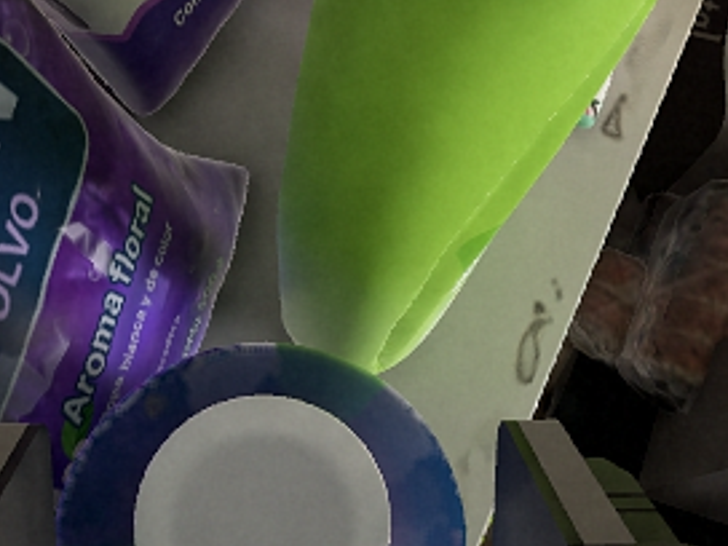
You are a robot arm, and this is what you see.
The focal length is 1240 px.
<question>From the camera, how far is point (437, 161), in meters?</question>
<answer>Estimated at 0.228m.</answer>
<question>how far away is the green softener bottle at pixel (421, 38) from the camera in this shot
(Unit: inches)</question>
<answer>8.3in.</answer>
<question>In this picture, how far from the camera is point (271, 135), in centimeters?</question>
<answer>The camera is 44.6cm from point (271, 135).</answer>
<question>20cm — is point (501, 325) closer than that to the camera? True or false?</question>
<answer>False.</answer>
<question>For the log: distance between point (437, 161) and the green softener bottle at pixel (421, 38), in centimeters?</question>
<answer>Somewhere around 2.6cm.</answer>
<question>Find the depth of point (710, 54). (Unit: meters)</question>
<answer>I'd say 1.141m.</answer>
